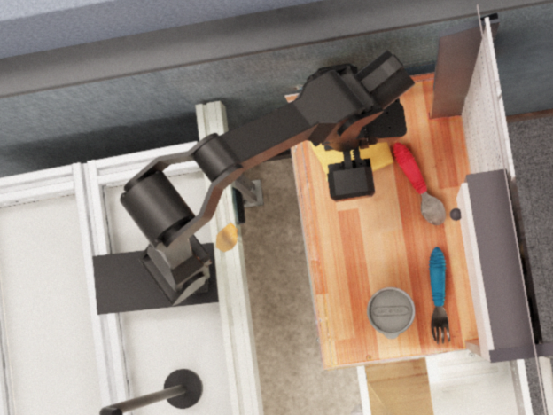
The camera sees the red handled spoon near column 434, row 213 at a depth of 1.27 meters.
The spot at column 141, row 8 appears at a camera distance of 1.10 meters.
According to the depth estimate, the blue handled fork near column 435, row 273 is 1.25 meters from the camera.
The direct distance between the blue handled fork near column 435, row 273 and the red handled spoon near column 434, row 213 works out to 0.09 meters.
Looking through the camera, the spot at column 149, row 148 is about 1.65 meters away.
